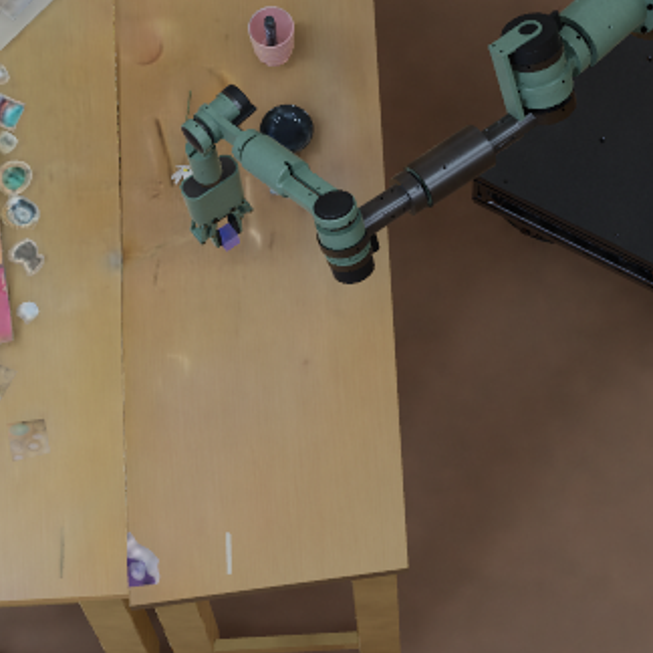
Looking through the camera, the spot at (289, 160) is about 3.9 m away.
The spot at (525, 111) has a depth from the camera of 4.0 m.
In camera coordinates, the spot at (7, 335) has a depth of 4.4 m.
